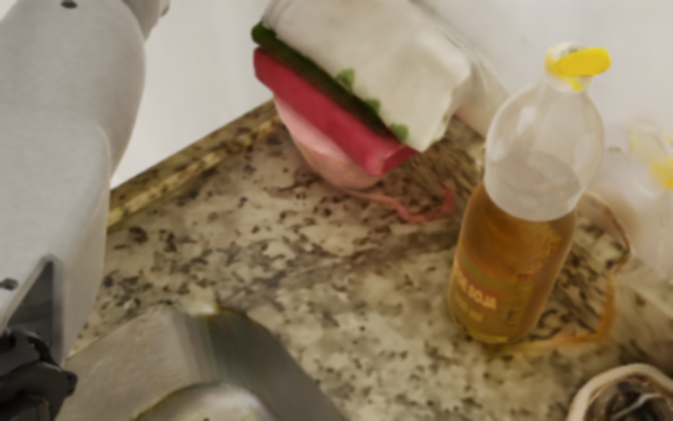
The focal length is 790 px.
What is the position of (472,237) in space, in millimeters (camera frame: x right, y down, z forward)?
(87, 17, 501)

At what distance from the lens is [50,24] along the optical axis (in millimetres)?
499

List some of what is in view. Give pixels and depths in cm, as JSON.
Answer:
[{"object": "red-pink slab", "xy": [285, 83], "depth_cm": 60.5}, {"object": "white folded cloth", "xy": [410, 46], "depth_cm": 55.5}]

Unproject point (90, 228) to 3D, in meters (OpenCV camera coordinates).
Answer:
(-0.124, 0.009, 0.396)

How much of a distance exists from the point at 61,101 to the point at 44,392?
0.594 feet

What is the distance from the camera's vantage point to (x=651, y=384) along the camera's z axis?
1.784 feet

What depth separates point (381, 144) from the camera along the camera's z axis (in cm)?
56.2

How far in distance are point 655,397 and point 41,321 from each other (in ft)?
1.298

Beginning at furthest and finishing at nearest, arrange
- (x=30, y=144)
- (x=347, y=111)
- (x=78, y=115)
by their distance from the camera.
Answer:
(x=347, y=111)
(x=78, y=115)
(x=30, y=144)

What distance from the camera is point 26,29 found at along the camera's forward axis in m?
0.495

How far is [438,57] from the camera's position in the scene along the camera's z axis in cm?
54.4

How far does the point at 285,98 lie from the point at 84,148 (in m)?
0.221

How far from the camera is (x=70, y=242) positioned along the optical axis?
1.229 ft

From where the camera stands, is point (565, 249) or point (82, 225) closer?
point (82, 225)

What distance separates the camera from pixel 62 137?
42.8 cm

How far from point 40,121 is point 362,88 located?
0.225 meters

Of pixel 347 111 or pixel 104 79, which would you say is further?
pixel 347 111

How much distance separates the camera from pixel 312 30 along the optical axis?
594mm
